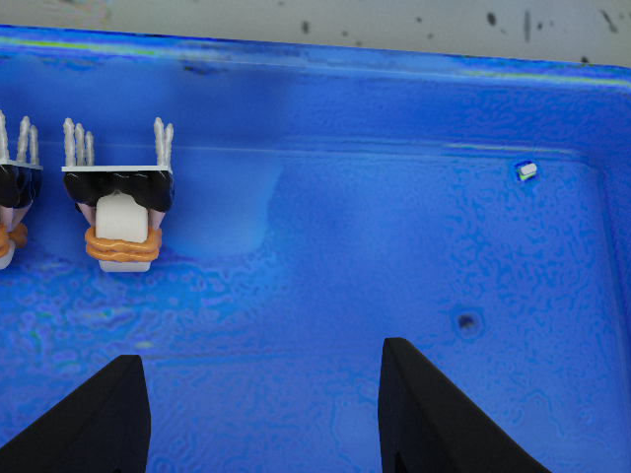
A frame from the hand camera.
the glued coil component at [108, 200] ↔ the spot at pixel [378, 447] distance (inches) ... 4.0
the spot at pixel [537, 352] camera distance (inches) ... 7.8
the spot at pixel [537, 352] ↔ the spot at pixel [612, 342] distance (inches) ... 1.0
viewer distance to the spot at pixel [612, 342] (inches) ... 8.0
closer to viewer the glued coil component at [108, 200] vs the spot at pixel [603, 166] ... glued coil component at [108, 200]
